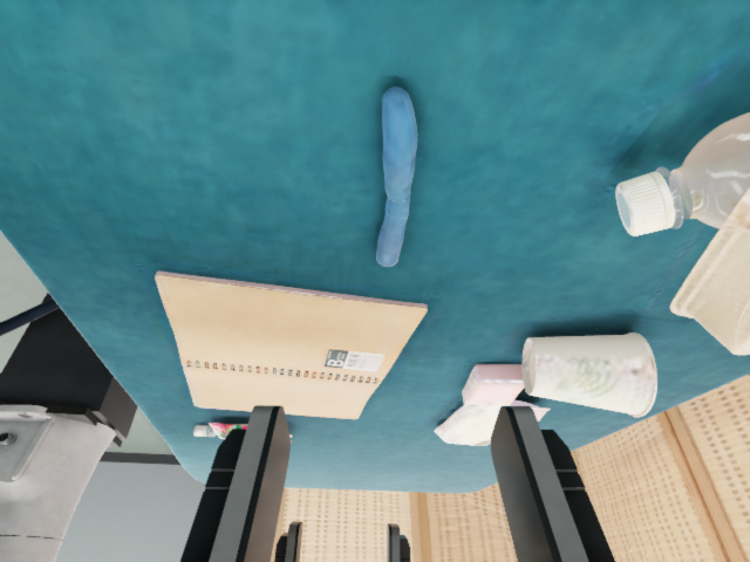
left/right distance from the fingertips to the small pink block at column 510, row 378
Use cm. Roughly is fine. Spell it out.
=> Right: fourteen centimetres
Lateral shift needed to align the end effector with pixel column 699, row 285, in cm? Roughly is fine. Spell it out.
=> Right: twenty-four centimetres
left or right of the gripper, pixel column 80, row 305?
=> Left
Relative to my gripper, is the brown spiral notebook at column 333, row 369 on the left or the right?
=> Left
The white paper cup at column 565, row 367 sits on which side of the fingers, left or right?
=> Right
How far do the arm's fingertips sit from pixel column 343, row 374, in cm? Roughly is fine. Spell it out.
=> Thirty-four centimetres
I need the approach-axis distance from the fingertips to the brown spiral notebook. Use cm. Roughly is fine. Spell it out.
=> Twenty-two centimetres
